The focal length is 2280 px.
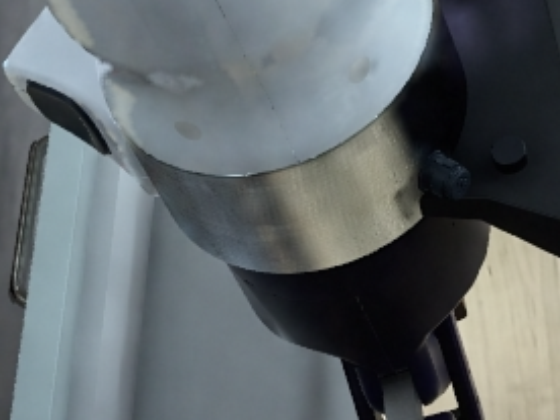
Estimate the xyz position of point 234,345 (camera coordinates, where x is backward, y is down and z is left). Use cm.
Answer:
(-112.3, 6.7, 2.2)

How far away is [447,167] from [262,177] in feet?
0.17

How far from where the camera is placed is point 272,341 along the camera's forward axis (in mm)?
1122

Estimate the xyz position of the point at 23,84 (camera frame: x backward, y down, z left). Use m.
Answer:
(-0.633, -0.035, 0.071)

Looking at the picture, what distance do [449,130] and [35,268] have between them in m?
0.46

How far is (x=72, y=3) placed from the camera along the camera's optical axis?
515mm

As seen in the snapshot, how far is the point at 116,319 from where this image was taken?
3.480ft

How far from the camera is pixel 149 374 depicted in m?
1.12

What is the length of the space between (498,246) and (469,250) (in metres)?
0.32

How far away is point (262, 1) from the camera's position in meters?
0.51

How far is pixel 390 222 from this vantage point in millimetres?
582

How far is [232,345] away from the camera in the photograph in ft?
3.68

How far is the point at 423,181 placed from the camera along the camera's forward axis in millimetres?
579

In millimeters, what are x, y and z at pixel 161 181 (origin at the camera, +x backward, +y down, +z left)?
(-580, -7, 30)

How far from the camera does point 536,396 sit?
2.962 ft
